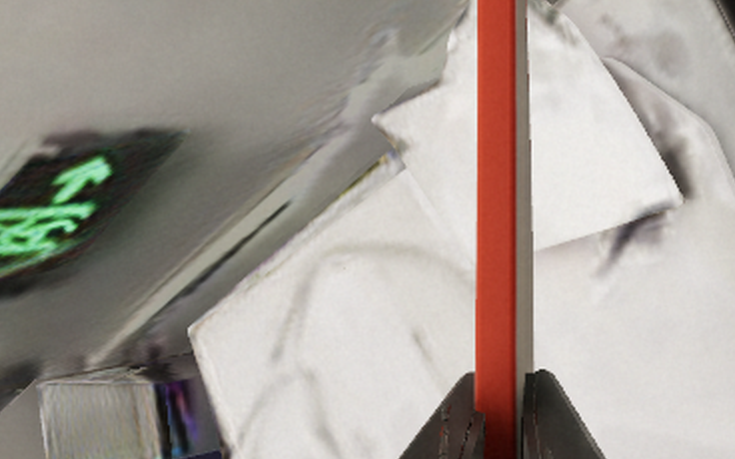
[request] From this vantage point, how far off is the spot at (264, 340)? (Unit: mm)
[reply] It's about 887 millimeters away.
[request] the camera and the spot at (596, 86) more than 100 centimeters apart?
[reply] no
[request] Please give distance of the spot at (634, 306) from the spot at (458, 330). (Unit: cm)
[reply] Straight line: 12.7 centimeters.
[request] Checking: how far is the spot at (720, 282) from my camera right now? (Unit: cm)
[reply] Roughly 62.5 centimeters.
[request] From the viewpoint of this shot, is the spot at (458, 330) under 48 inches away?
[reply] yes
